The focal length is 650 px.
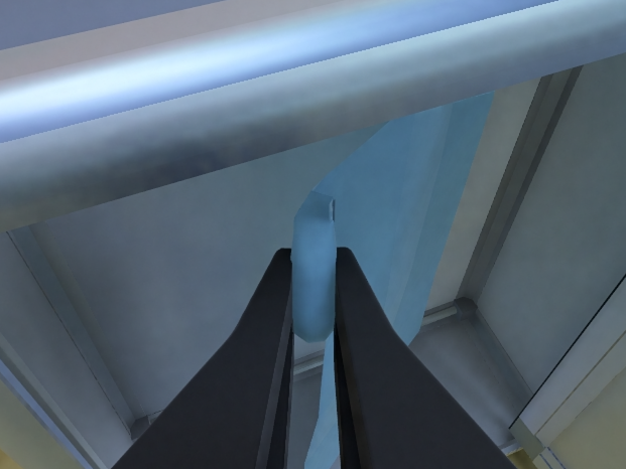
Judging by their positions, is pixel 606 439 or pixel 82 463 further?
pixel 606 439

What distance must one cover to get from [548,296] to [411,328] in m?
0.07

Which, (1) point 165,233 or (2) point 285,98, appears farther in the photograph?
(1) point 165,233

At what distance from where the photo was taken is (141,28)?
71 millimetres

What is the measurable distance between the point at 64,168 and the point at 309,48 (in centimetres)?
2.9

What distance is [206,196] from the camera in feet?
0.68

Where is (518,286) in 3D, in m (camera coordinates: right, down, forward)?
(0.097, 0.024, 0.305)

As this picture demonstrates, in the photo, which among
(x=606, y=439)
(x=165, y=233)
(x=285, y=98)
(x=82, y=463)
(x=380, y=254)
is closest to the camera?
(x=285, y=98)

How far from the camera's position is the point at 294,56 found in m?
0.07

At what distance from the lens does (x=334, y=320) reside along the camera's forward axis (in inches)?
5.15

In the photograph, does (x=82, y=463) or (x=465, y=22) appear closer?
(x=465, y=22)

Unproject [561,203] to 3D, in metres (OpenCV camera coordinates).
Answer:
(0.098, -0.012, 0.256)

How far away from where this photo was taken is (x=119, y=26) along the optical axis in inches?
2.81

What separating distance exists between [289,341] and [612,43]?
2.97 inches

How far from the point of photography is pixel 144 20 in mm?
72

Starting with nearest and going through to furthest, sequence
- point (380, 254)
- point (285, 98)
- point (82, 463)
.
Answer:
point (285, 98) < point (82, 463) < point (380, 254)

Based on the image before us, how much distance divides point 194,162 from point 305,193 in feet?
0.51

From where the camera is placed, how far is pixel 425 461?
7.4 cm

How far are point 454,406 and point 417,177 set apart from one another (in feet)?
0.30

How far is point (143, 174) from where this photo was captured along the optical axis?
7.2 cm

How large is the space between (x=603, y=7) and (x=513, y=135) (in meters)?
0.17

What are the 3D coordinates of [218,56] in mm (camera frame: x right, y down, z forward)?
(-10, -19, 70)

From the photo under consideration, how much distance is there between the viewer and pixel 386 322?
0.338 feet
